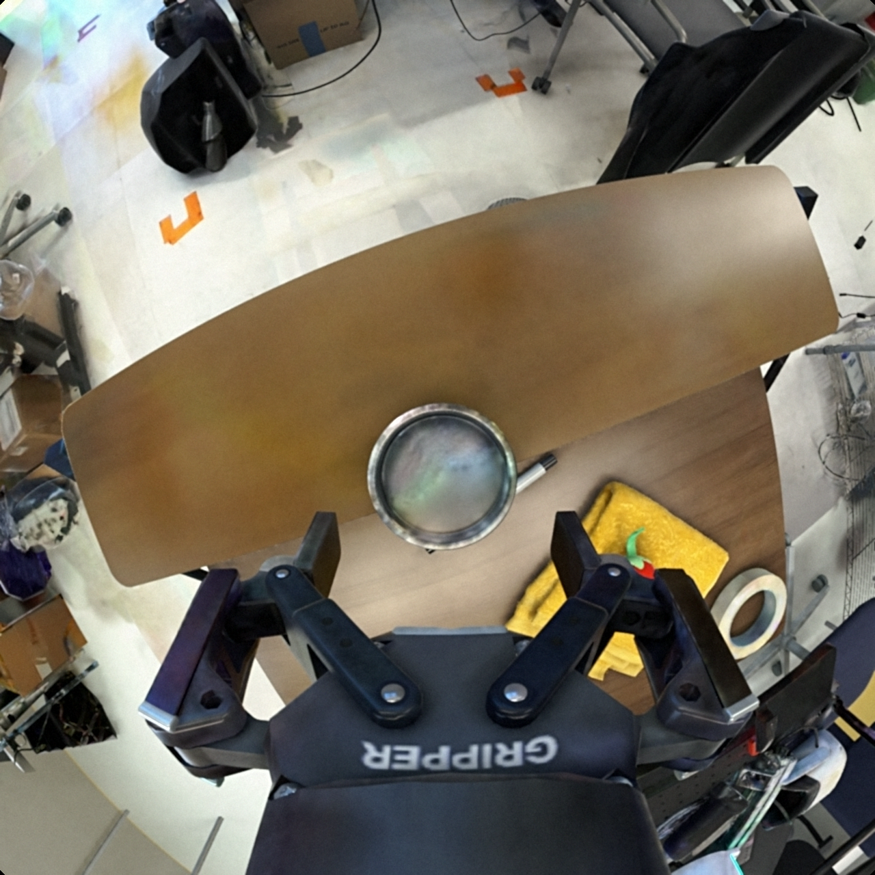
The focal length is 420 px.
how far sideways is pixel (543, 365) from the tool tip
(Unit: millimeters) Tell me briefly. It's 58mm to the right.
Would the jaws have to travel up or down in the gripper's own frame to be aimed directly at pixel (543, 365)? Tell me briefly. Move up.
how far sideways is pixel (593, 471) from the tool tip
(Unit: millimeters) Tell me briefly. It's 141mm to the right.
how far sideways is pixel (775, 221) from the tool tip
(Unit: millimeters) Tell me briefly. It's 259mm to the right.
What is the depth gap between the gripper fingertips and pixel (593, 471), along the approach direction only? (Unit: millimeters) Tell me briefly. About 186mm.
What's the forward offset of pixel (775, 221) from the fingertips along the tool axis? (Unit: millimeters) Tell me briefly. Roughly 116mm ahead of the tips.
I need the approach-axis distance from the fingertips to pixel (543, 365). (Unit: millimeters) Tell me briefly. Looks like 83mm.
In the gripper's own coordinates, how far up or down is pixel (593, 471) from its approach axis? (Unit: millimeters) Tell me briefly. It's 67mm down in the gripper's frame.
